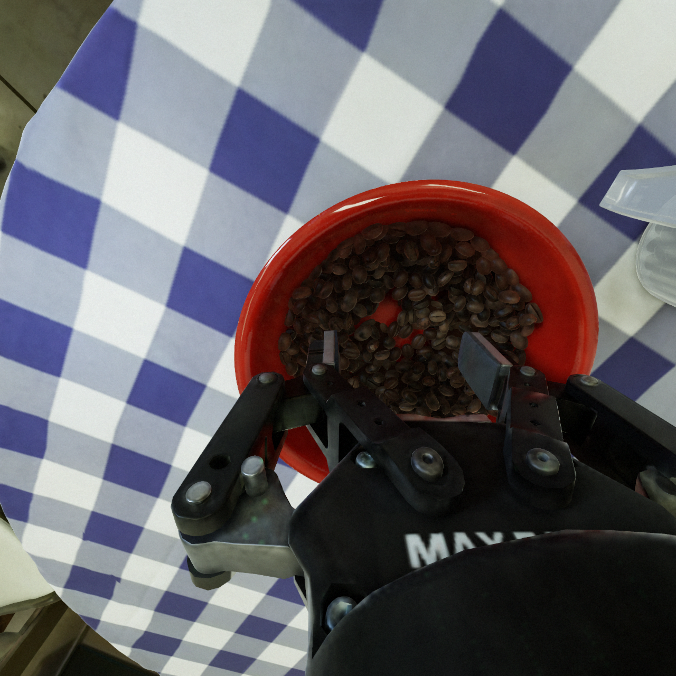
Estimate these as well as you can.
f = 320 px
Based on this photo, what's the distance between pixel (113, 334) and the red bowl at (546, 251)? [cm] Round it. Number only.
23
Based on this photo, what's the distance between pixel (215, 243) and pixel (381, 319)? [cm] Round it. Number only.
10
Based on this photo, what's the distance between pixel (273, 257) and pixel (404, 30)? [cm] Round it. Number only.
12
